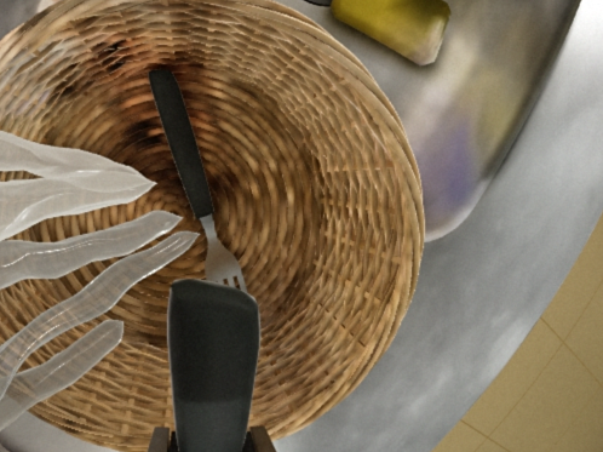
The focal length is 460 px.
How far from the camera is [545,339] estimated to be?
156.1 cm

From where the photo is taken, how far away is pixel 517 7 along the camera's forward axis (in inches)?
16.34

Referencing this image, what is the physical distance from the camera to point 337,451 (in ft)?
1.220

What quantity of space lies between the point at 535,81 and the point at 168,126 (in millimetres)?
303

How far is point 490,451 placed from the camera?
5.361ft

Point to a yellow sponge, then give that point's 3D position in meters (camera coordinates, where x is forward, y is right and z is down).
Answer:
[379,5], at (0.397, 0.082, -0.203)

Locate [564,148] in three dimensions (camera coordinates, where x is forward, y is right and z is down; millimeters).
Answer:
(362, 237, -62)

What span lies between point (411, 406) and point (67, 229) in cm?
31.4

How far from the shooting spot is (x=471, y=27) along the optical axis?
0.438 m

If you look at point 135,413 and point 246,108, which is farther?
point 246,108

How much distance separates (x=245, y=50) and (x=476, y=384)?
34.5 centimetres

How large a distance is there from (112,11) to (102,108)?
94 mm

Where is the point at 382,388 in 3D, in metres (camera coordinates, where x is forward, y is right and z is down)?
(0.366, 0.071, 0.133)

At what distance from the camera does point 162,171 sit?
0.284 m

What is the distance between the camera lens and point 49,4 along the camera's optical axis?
0.248 metres

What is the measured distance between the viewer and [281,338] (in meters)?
0.298

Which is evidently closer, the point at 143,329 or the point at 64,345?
the point at 64,345

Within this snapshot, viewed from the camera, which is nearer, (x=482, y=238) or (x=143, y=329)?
(x=143, y=329)

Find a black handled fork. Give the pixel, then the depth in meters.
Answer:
(218,407), 0.091 meters
